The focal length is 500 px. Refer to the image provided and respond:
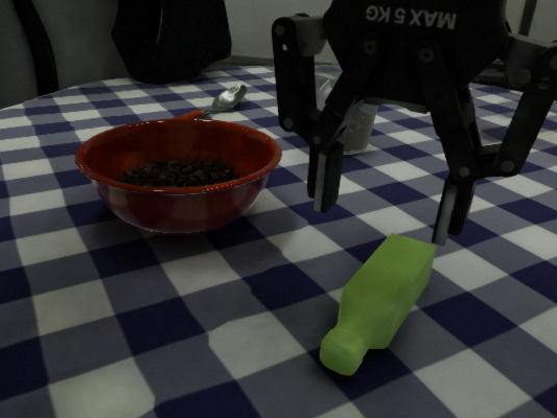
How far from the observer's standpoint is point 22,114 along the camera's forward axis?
2.136 feet

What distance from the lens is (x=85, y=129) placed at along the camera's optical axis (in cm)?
61.0

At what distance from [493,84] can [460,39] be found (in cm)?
140.5

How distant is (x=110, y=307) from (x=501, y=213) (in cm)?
34.0

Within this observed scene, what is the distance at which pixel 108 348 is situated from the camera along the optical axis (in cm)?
28.1

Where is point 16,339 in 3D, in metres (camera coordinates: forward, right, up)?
(0.284, -0.150, -0.075)

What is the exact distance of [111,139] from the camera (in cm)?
43.5

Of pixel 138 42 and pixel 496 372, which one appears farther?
pixel 138 42

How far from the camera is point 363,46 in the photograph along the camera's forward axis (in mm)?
232

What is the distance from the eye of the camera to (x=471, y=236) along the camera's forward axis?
414 mm

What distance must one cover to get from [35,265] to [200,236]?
0.393ft

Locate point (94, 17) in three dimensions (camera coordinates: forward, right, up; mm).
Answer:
(834, -308, 321)

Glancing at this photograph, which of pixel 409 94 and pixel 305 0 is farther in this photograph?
pixel 305 0

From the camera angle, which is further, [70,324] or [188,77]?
[188,77]

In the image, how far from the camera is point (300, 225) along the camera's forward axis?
418 mm

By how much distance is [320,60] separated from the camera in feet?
6.028

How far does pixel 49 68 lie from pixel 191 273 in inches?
22.07
